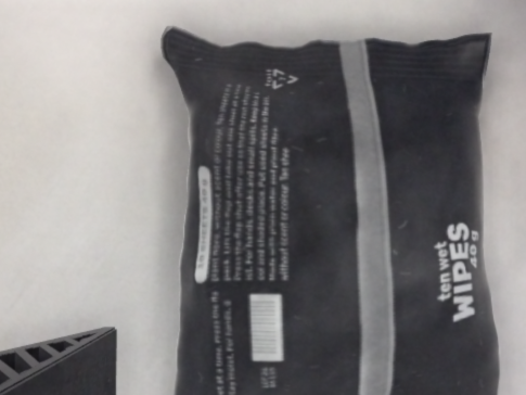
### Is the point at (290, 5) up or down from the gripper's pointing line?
To aim directly at the point at (290, 5), the end effector must shift, in its own frame, up.

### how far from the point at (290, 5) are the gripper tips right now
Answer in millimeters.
The straight-line distance between the gripper tips and the point at (290, 5) is 103 mm.

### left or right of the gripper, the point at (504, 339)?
For alignment with the point at (504, 339), the direction of travel is right.

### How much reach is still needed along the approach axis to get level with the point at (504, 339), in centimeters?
Measured along the approach axis, the fingertips are short of the point at (504, 339) by 1.3 cm.

